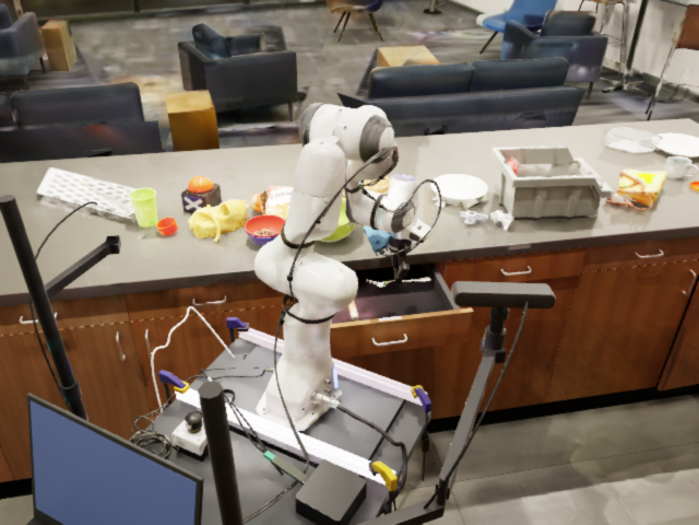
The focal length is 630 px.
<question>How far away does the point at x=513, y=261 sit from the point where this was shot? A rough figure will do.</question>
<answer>Its depth is about 7 feet.</answer>
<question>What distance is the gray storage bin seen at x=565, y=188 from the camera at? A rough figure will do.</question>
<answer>The depth is 7 feet.</answer>
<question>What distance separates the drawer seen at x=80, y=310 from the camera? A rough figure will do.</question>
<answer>Around 6 feet.</answer>
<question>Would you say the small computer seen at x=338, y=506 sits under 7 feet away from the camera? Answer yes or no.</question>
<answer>Yes</answer>
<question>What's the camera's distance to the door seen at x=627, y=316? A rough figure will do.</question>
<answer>8 feet or so.</answer>
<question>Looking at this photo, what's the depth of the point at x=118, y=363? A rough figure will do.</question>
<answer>7 feet, roughly.</answer>
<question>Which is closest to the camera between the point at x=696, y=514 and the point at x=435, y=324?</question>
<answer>The point at x=435, y=324 sits closer.</answer>
